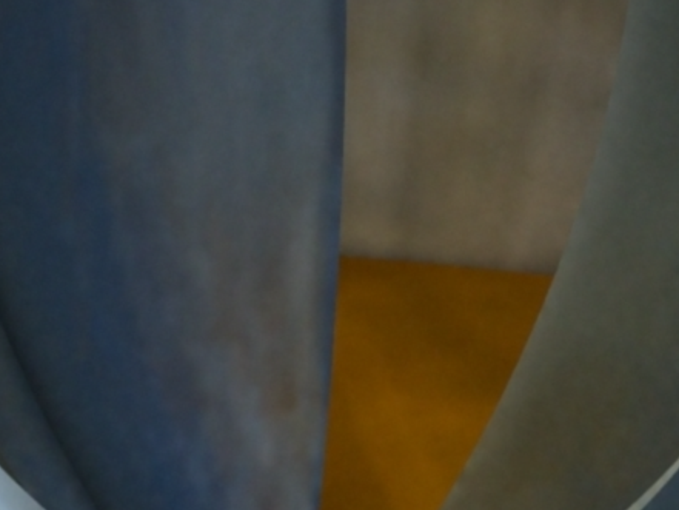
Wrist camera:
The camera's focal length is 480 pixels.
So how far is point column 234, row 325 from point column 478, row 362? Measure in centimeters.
67.9

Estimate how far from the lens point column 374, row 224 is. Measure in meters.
0.928

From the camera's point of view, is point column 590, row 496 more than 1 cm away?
yes

